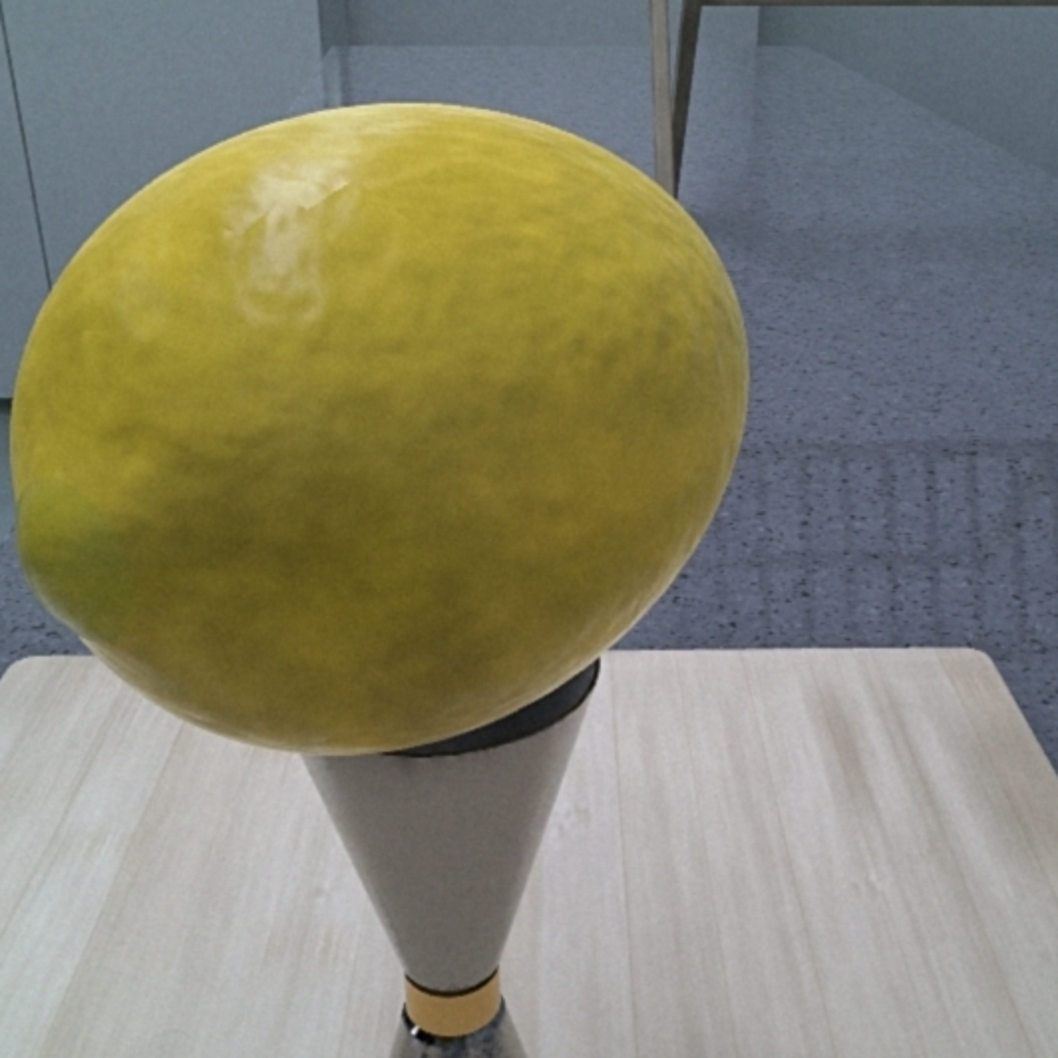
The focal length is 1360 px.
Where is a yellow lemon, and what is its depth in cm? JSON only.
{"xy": [275, 543], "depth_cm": 11.0}
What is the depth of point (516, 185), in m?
0.124
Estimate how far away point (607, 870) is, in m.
0.302
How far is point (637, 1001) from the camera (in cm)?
26.7
